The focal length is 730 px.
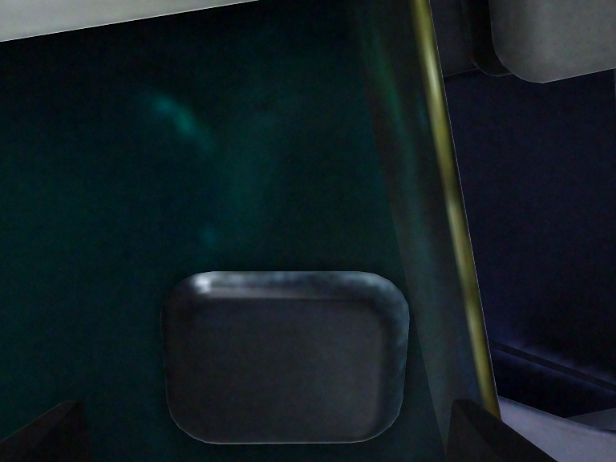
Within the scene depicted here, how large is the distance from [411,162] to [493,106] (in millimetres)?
692

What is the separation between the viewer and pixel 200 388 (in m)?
0.138

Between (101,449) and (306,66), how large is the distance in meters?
0.088

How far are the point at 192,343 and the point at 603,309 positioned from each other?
0.851 meters

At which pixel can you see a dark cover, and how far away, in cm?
[323,387], 13.8 cm

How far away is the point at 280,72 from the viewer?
11.8 centimetres

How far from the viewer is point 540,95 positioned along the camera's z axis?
778 mm

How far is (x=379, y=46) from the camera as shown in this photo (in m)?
0.116

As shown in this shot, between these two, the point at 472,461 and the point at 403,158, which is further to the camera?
the point at 403,158

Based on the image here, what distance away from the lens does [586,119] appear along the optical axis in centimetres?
79.0

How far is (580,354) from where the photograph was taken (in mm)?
918

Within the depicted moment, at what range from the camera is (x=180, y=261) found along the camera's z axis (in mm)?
131

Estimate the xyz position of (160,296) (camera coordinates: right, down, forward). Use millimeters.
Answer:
(-27, 12, 134)

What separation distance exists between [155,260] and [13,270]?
0.084 ft

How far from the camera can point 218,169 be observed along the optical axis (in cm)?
12.4

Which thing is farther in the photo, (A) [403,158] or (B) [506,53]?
(B) [506,53]

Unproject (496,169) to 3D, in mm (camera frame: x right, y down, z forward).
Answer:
(209, -68, 812)

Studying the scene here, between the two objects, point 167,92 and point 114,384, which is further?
point 114,384
